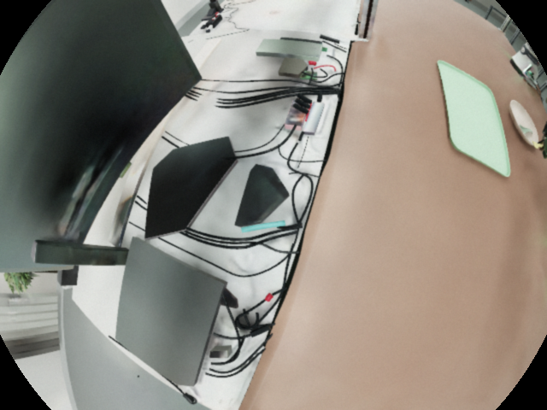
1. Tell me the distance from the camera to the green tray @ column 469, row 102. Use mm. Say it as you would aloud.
Three hundred eighty-eight millimetres
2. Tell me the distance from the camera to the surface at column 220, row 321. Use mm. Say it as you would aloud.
Three hundred ninety-three millimetres
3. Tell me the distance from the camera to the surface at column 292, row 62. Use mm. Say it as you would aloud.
Four hundred ninety-two millimetres
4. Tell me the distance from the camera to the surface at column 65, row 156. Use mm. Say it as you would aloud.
One hundred ninety-one millimetres
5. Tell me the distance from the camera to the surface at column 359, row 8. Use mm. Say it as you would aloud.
Five hundred fifty-five millimetres
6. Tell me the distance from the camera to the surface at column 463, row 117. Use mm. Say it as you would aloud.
Three hundred eighty-four millimetres
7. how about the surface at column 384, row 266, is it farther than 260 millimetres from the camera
Yep
